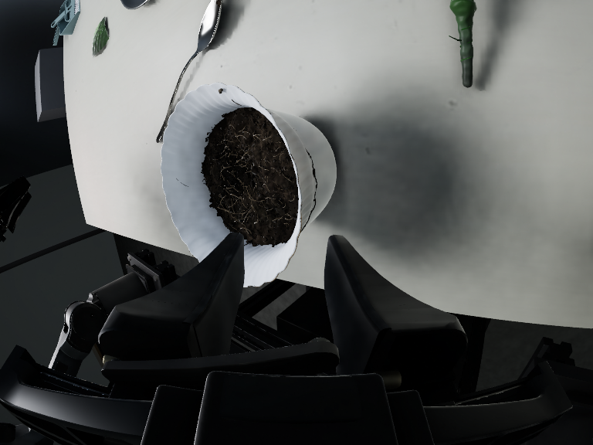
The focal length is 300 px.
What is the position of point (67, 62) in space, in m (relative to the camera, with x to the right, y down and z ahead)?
(-0.618, -0.433, 0.543)

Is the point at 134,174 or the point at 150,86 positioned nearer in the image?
the point at 150,86

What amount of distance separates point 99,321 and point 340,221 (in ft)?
1.26

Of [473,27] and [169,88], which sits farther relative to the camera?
[169,88]

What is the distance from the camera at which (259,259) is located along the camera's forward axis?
0.19 m

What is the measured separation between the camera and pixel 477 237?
16.6cm

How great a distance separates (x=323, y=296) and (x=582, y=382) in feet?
2.09

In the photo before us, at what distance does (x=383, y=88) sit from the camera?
17.3cm

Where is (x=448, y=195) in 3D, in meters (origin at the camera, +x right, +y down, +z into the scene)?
(0.097, -0.017, 0.170)

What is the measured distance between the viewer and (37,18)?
0.64 m

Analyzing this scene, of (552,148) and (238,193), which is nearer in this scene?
(552,148)

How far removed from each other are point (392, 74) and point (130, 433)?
0.20 m

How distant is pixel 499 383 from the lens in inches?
34.31

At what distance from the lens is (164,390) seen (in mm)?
33

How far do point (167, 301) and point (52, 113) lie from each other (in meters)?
1.36

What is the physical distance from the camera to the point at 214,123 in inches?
7.52

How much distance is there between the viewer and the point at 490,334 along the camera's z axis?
86.2cm
